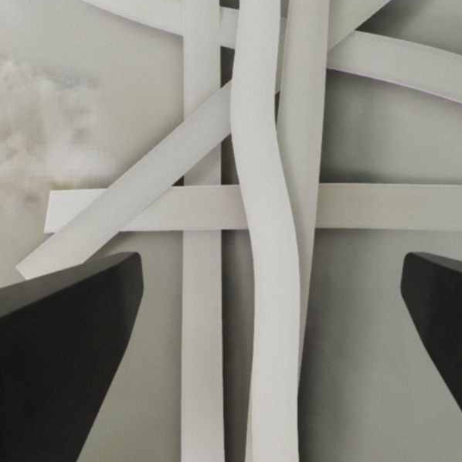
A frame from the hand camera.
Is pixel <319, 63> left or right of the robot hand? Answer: right
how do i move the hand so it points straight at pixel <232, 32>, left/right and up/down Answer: left by 0.013 meters / up by 0.072 meters
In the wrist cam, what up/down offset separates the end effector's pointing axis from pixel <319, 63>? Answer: up by 0.056 meters
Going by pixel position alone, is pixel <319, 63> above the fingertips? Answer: yes
